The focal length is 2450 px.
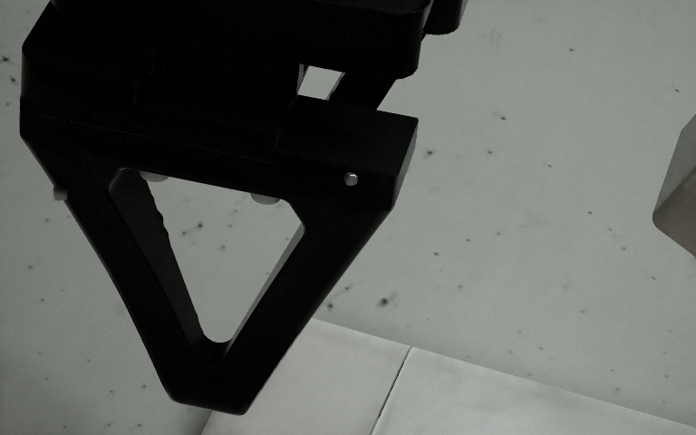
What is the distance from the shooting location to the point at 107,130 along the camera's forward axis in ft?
1.360

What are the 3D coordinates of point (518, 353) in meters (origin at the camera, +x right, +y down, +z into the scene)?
(0.041, 0.033, 0.593)

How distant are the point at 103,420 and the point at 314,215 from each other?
0.169 metres

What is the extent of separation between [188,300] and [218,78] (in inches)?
2.30

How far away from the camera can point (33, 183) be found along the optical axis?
62.7 centimetres

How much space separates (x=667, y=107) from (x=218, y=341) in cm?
14.8

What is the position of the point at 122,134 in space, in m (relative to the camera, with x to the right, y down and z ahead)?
(-0.038, -0.014, 0.414)

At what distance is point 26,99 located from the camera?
0.416m

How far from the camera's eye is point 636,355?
594 mm

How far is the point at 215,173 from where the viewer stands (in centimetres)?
41.5

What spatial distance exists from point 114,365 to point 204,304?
0.029 meters

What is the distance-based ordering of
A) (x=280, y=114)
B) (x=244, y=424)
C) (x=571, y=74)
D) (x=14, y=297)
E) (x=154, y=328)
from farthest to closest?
(x=571, y=74)
(x=14, y=297)
(x=244, y=424)
(x=154, y=328)
(x=280, y=114)

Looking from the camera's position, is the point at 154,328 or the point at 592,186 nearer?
the point at 154,328

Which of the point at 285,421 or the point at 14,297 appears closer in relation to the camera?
the point at 285,421

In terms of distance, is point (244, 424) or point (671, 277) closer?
point (244, 424)

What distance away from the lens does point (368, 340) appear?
22.45 inches

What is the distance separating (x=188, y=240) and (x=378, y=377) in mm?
78

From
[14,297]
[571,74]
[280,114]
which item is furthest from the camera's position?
[571,74]

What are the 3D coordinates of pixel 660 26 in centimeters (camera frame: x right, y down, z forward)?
(8.7, -5.3, 68.4)

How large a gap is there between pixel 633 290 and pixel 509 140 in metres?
0.061

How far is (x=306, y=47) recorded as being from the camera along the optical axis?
0.408 meters

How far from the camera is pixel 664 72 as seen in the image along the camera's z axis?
0.670 m

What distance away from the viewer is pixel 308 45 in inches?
16.06
